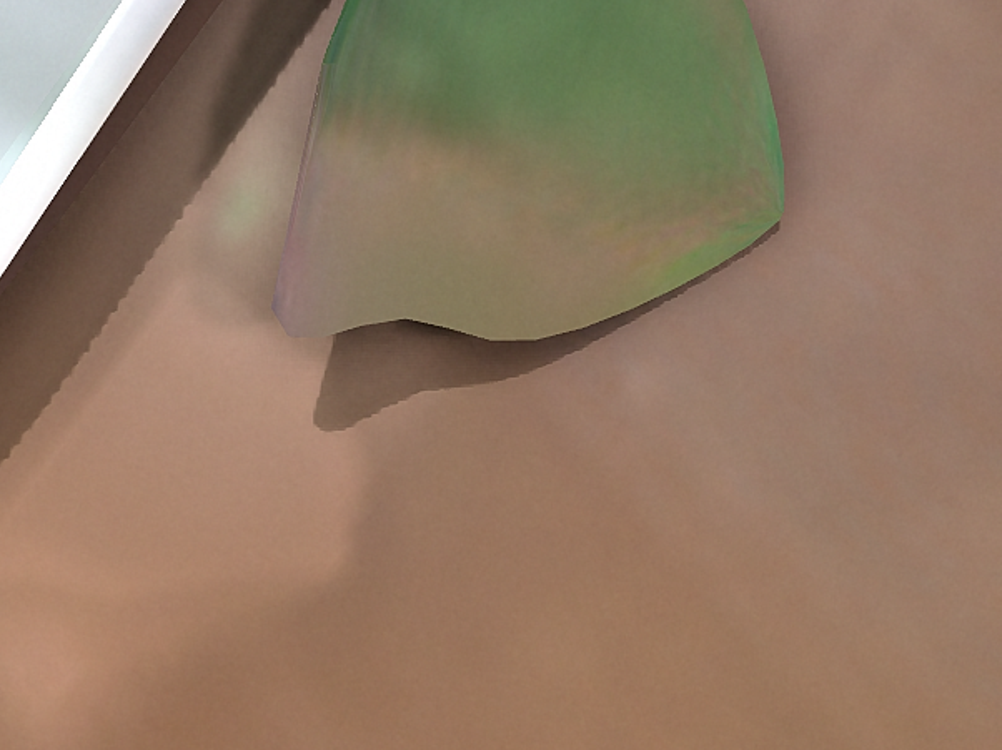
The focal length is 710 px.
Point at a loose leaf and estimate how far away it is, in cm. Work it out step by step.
Location: (605, 29)
Edges: (326, 49), (780, 143)
Apparent size = sqrt((780 - 326)^2 + (143 - 49)^2) = 464 px
Actual size: about 5.1 cm
Distance = focal length * actual size / apparent size = 710 * 5.1 / 464 = 7.8 cm
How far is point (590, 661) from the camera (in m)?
0.08
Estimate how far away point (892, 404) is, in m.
0.08
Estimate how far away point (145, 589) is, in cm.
9.8
